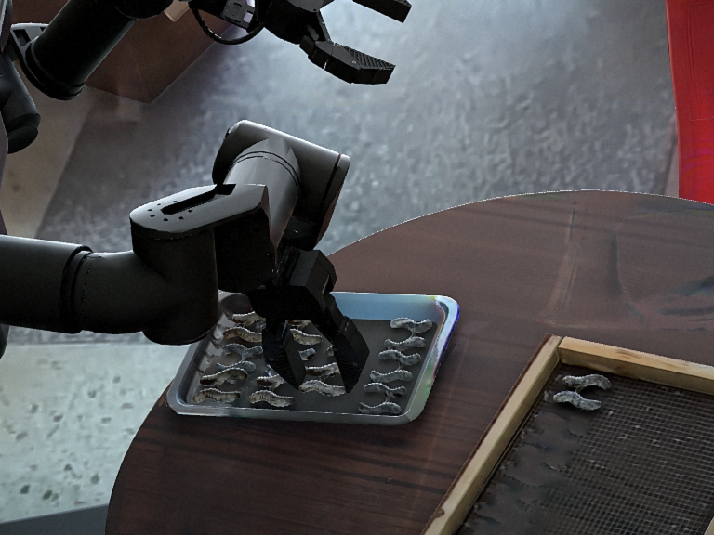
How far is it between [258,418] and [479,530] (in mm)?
315

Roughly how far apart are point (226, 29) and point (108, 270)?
2.361 meters

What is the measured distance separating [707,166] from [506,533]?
4.418 feet

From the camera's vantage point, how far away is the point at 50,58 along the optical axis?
11.435ft

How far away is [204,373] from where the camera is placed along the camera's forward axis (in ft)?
11.096

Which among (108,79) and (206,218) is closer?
(206,218)

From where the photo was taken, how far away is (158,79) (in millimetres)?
4997

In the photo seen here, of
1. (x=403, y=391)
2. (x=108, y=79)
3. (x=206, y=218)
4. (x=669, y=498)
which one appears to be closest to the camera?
(x=206, y=218)

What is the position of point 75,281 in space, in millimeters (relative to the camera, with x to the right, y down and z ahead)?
(-262, 13, 2788)

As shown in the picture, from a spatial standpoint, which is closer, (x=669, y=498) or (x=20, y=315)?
(x=20, y=315)

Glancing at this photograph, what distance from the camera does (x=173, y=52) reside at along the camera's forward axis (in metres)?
5.004

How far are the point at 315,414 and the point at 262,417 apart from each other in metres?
0.061

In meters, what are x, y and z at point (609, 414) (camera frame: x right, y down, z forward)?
(0.268, 0.157, 3.187)

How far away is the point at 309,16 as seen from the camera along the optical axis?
3415 mm

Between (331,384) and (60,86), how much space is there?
50.0 cm

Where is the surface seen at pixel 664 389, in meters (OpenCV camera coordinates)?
(0.327, 0.130, 3.196)

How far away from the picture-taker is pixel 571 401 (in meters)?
3.201

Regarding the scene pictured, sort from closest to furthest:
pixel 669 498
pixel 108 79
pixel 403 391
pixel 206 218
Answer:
pixel 206 218 < pixel 669 498 < pixel 403 391 < pixel 108 79

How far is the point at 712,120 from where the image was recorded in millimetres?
4273

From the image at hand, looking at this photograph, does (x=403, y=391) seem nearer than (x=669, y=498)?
No

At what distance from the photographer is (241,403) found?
10.931 feet

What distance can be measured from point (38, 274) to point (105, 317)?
0.249 feet

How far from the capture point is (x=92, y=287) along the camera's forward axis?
2780 mm
